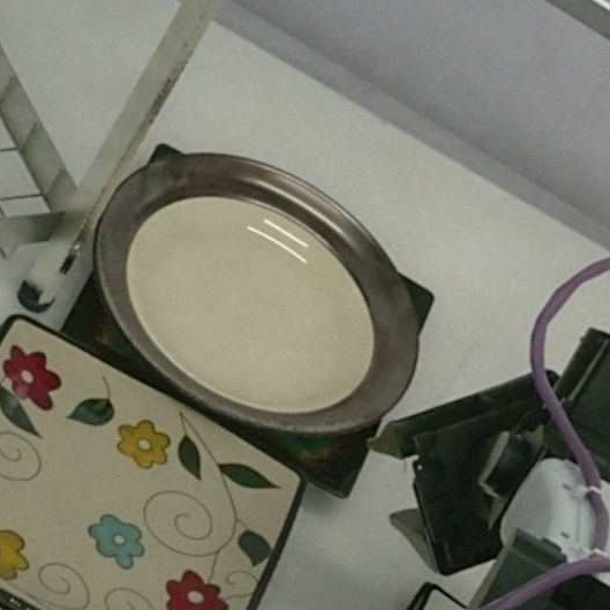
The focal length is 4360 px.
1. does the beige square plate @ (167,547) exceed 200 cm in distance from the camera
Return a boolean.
true
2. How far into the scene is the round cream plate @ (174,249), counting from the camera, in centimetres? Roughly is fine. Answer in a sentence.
In camera coordinates, the round cream plate @ (174,249) has a depth of 278 cm.
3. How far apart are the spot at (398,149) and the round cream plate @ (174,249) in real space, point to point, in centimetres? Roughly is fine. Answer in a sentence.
The distance from the spot at (398,149) to the round cream plate @ (174,249) is 25 cm.
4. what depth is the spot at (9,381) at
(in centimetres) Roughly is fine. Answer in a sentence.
The distance between the lens and the spot at (9,381) is 265 cm.
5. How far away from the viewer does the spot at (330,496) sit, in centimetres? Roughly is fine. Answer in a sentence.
The spot at (330,496) appears at a camera distance of 273 cm.
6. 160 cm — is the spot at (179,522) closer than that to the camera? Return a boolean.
false
